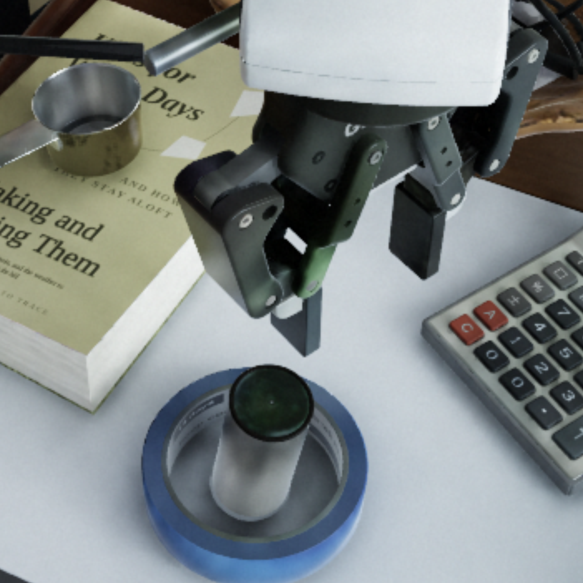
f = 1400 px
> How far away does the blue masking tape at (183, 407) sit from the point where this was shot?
606 mm
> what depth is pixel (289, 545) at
568 mm
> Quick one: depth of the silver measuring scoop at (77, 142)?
642 mm
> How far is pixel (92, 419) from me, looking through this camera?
628 mm
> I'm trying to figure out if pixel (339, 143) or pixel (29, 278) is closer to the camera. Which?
pixel (339, 143)
